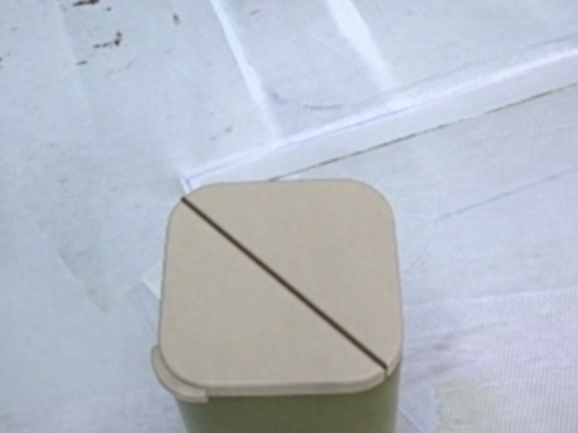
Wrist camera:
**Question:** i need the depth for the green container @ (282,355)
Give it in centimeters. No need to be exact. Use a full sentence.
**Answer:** The green container @ (282,355) is at a depth of 21cm.

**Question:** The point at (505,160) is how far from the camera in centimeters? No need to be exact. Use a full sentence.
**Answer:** The z-distance from the camera to the point at (505,160) is 40cm.

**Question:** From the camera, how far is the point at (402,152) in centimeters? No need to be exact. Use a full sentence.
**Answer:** The range from the camera to the point at (402,152) is 40cm.

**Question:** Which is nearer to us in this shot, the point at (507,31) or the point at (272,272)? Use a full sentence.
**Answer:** Looking at the point at (507,31) and the point at (272,272), the camera sits closer to the point at (272,272).

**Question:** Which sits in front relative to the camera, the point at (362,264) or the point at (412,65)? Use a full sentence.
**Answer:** From the camera's viewpoint, the closer of the point at (362,264) and the point at (412,65) is the point at (362,264).

